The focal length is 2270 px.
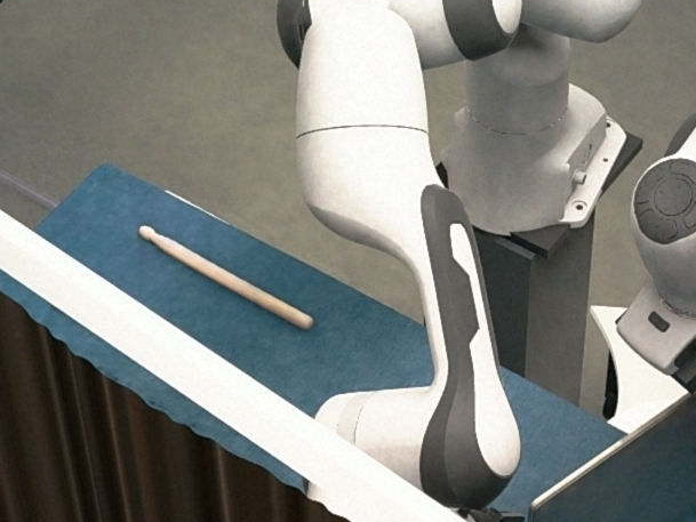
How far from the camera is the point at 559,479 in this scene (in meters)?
2.26

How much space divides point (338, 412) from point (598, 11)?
22.24 inches

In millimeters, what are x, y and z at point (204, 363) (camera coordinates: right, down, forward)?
(-67, 48, 1050)

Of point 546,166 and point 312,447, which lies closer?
point 312,447

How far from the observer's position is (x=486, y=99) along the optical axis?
2.35 meters

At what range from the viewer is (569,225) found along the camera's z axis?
8.100ft

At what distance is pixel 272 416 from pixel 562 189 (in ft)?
4.74

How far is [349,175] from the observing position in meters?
1.83

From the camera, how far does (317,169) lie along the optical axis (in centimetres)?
184.9

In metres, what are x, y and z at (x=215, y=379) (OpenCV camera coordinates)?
(-0.061, 0.055, 1.041)

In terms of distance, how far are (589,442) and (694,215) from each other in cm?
52.9

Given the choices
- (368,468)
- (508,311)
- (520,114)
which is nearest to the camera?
(368,468)

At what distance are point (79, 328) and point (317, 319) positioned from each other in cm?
25.2

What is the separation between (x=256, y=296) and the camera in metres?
2.41

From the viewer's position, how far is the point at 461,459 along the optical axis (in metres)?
1.76

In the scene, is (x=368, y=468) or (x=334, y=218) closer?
(x=368, y=468)

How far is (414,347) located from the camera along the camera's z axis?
2.37 metres

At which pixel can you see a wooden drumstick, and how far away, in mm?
(244, 291), 2417 mm
